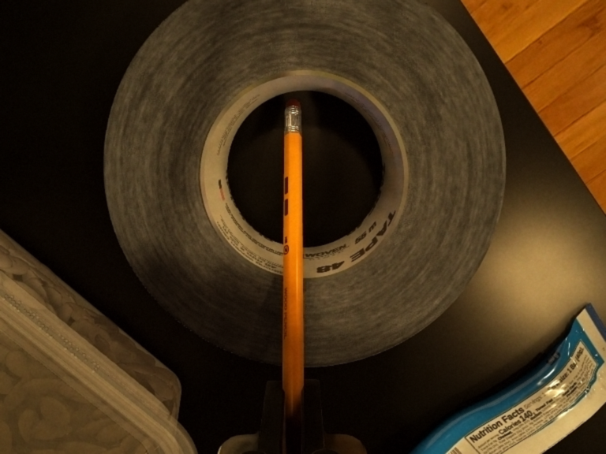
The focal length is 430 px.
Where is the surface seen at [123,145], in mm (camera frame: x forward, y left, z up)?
(164, 69, 31)

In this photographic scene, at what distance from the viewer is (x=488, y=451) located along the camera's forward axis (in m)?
0.222

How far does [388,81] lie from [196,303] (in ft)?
0.375

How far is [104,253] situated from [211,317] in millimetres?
82

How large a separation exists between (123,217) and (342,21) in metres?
0.111

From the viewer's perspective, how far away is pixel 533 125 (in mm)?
206

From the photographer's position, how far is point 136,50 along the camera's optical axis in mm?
202

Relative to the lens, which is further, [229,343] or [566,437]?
[566,437]

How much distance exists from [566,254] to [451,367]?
0.272ft

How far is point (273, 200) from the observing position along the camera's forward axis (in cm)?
21.4

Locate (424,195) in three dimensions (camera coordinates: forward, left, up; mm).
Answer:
(163, -46, 12)

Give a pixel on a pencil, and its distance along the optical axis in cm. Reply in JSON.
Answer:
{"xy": [293, 184], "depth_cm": 17.5}

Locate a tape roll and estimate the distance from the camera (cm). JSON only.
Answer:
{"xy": [209, 83], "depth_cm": 15.8}

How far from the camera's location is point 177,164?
0.536 feet

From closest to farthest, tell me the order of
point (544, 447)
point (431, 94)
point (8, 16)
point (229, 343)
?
point (431, 94) < point (229, 343) < point (8, 16) < point (544, 447)

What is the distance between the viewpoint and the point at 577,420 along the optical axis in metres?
0.219

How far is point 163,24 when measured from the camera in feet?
0.511

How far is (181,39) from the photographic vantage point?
0.156 m
